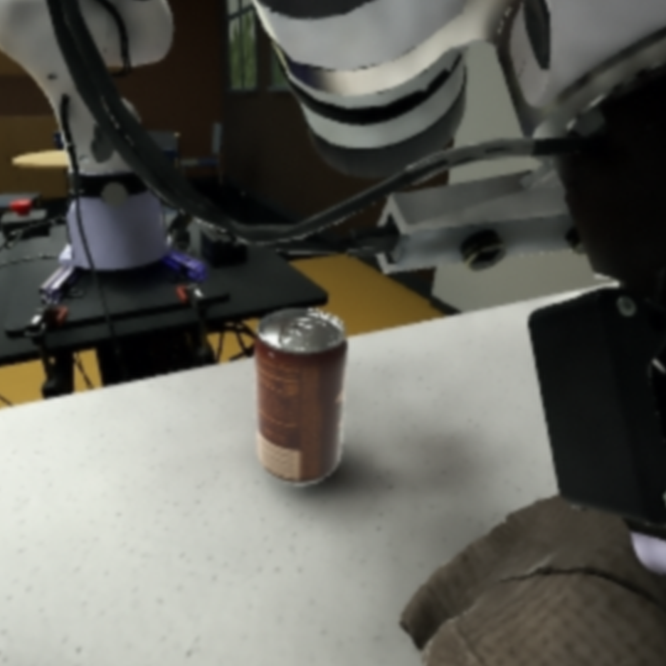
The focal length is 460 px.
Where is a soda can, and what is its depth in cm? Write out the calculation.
Location: (284, 398)
Opposite edges: (300, 308), (300, 485)
Size in pixels = 485 - 308 = 177 px
Physical size ~ 11.2 cm
Distance = focal length * physical size / size in pixels = 460 * 11.2 / 177 = 29.1 cm
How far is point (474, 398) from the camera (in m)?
0.383
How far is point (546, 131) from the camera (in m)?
0.170
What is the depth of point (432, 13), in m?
0.178
